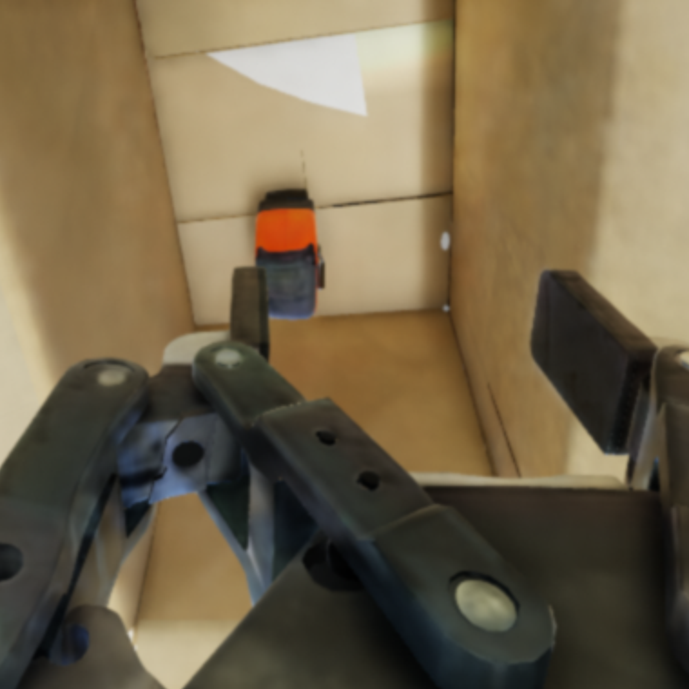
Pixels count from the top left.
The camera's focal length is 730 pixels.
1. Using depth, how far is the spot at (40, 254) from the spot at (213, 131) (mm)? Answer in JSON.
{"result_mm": 249}
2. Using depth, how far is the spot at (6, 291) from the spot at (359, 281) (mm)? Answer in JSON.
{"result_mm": 348}
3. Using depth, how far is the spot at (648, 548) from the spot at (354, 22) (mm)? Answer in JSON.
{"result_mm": 422}
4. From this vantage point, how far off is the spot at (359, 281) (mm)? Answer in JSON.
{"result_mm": 576}
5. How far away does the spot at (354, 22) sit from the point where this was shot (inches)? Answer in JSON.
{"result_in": 17.7}
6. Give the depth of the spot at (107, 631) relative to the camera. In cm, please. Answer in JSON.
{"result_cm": 8.3}
